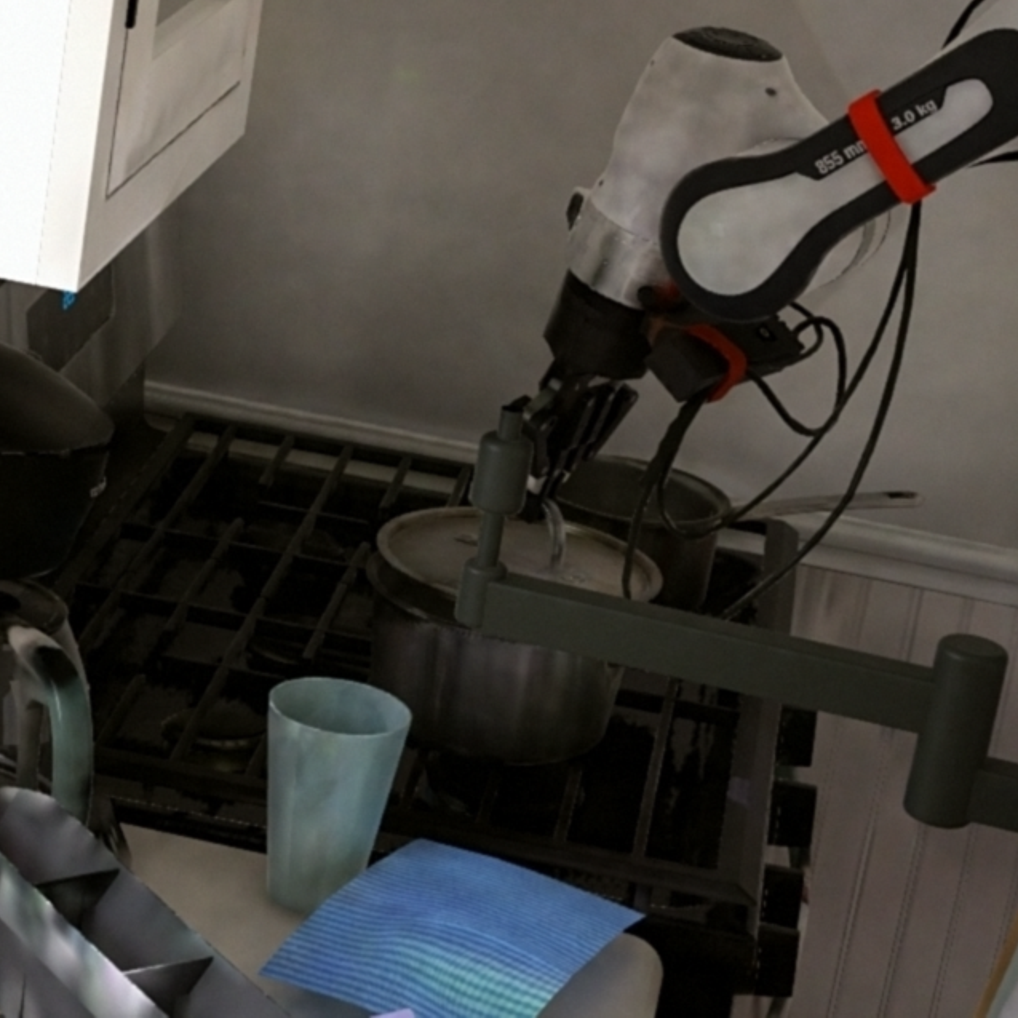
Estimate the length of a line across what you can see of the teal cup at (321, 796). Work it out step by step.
True size ~ 7.3 cm
Endpoints: (268, 796), (386, 797)
Size in pixels = sqrt((386 - 268)**2 + (797 - 796)**2) = 118 px
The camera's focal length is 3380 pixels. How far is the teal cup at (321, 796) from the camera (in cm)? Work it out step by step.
Distance = focal length * true size / size in pixels = 3380 * 7.3 / 118 = 209.1 cm
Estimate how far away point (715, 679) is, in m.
1.726
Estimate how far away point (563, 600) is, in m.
1.738
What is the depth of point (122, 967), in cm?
173.9
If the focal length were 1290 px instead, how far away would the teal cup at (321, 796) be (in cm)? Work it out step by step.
Distance = focal length * true size / size in pixels = 1290 * 7.3 / 118 = 79.8 cm
